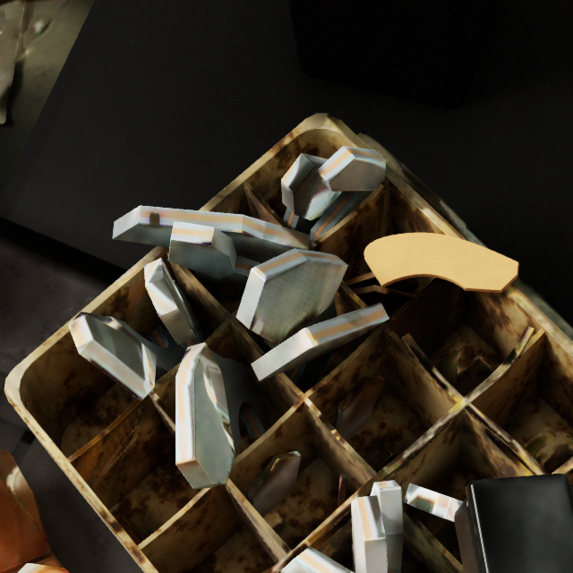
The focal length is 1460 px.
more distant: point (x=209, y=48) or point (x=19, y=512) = point (x=209, y=48)
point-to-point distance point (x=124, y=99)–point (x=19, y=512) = 17.2 inches
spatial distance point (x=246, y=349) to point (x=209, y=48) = 16.1 inches
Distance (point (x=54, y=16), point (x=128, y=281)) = 30.1 inches
